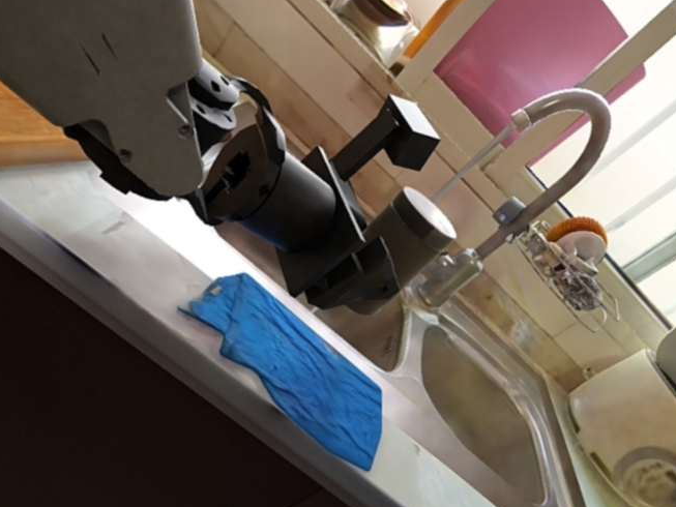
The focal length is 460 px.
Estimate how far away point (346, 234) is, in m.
0.303
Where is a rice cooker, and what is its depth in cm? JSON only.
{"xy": [653, 420], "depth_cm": 73.5}
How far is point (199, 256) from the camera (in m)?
0.438
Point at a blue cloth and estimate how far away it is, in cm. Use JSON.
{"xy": [274, 350], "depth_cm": 42.4}
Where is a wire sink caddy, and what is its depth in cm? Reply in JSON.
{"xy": [521, 234], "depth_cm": 68.6}
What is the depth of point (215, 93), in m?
0.229
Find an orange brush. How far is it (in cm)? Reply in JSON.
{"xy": [585, 257], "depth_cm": 66.8}
